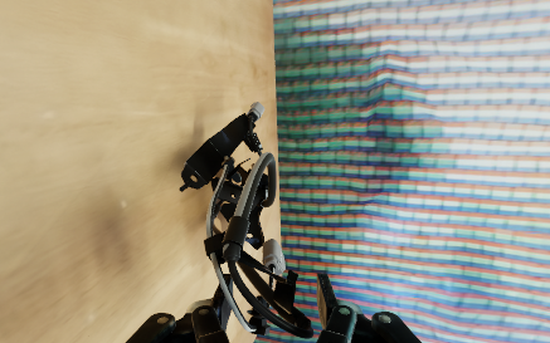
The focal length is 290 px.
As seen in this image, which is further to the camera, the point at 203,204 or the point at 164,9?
the point at 203,204

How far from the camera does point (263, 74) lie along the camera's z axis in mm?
464

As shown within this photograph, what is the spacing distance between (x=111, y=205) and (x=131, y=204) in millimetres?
18

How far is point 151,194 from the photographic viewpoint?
241 millimetres

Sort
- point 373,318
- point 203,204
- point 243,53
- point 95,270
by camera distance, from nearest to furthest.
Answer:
point 373,318 → point 95,270 → point 203,204 → point 243,53

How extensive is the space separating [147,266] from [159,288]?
28mm

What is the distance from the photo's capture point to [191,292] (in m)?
0.306

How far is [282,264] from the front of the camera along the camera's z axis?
0.914 feet

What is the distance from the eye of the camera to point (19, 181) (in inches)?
5.91

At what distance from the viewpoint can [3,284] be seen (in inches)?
5.80

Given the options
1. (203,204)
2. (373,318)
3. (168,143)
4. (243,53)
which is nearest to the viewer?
(373,318)

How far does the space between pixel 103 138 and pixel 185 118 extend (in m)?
0.092

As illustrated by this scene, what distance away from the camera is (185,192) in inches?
11.21

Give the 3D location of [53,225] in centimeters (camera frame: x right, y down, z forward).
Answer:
(-12.4, 3.0, 16.8)

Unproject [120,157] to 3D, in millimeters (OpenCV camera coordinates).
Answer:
(-109, -10, 208)

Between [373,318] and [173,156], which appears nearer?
[373,318]

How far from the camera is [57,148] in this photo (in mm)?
166

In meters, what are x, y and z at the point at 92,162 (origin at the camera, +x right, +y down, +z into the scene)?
(-0.116, -0.006, 0.188)

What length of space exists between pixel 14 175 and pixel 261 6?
40.1 centimetres

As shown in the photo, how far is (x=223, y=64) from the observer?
339 mm

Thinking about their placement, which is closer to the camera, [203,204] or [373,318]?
[373,318]

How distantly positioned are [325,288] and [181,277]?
16.6 centimetres

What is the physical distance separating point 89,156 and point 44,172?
0.028 meters
